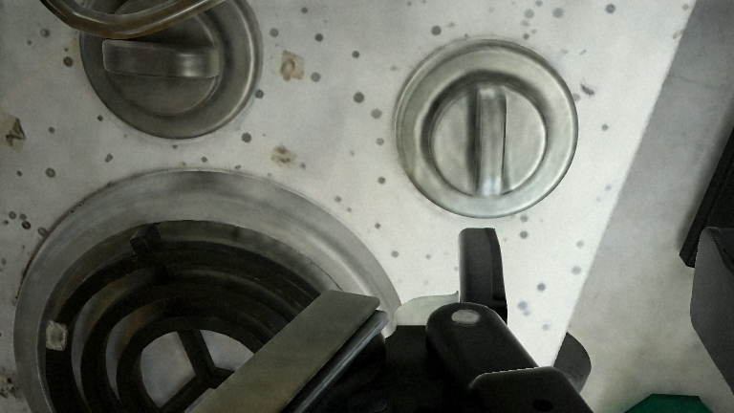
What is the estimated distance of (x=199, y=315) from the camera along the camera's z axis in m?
0.244

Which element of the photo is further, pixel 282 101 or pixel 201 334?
pixel 201 334

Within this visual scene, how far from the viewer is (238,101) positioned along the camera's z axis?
0.763 feet

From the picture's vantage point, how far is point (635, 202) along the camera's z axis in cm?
83.9

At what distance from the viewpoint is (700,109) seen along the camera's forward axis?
2.621 ft

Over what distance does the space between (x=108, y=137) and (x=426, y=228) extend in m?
0.103

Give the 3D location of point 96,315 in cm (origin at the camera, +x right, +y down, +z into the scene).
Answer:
(-8.9, 3.6, 26.1)

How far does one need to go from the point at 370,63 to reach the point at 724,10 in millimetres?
649

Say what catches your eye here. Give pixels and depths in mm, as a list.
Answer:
- hob knob (481, 130): 216 mm

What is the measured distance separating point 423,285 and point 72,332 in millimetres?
116

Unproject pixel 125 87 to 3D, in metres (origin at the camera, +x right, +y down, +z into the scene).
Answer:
(-0.069, -0.034, 0.228)

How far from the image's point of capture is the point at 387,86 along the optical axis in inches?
9.20

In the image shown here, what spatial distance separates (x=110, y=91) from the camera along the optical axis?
0.768ft

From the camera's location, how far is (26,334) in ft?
0.850

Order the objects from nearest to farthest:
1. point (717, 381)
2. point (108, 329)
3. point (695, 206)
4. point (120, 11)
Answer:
1. point (120, 11)
2. point (108, 329)
3. point (695, 206)
4. point (717, 381)

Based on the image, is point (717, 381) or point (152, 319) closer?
point (152, 319)

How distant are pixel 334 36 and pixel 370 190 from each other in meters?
0.048

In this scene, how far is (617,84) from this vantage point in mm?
230
